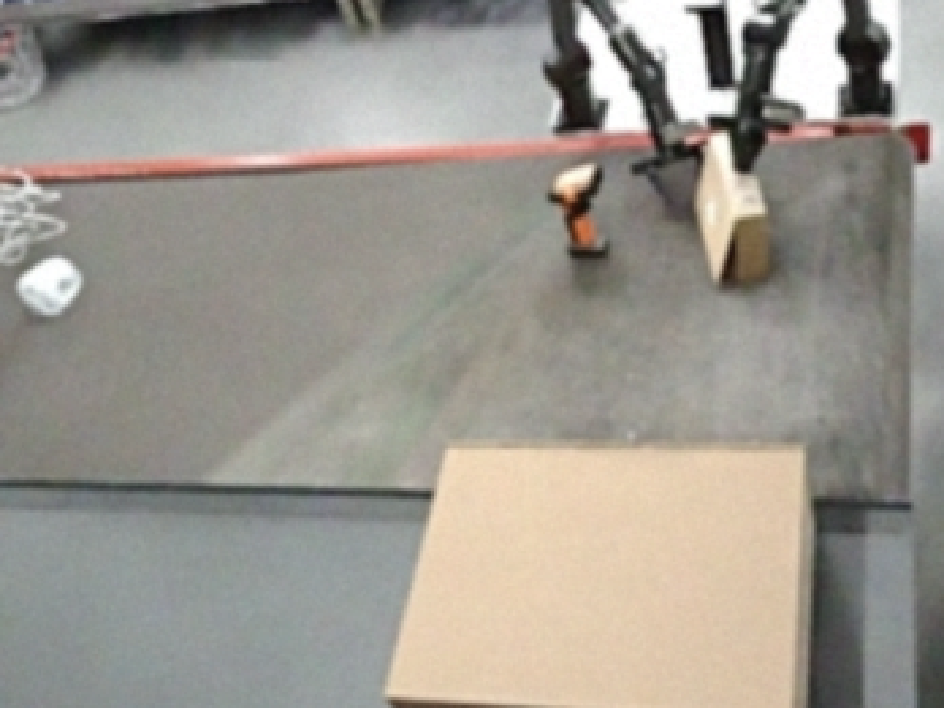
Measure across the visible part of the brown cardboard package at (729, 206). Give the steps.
Real size ≈ 26.9 cm
Edge pixels: (712, 136), (748, 281)
Apparent size = √((748 - 712)² + (281 - 136)²) = 149 px
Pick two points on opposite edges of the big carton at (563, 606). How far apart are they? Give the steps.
Real size ≈ 49.0 cm
Edge pixels: (407, 600), (810, 616)
Apparent size = √((810 - 407)² + (616 - 600)²) = 403 px
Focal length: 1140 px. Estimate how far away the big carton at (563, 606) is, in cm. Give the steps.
Distance = focal length × real size / apparent size = 1140 × 49.0 / 403 = 138.6 cm
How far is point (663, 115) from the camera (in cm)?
205.9
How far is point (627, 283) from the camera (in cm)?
201.3
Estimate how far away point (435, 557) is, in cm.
143.1
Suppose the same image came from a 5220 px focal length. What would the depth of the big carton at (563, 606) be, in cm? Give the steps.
Distance = focal length × real size / apparent size = 5220 × 49.0 / 403 = 634.7 cm
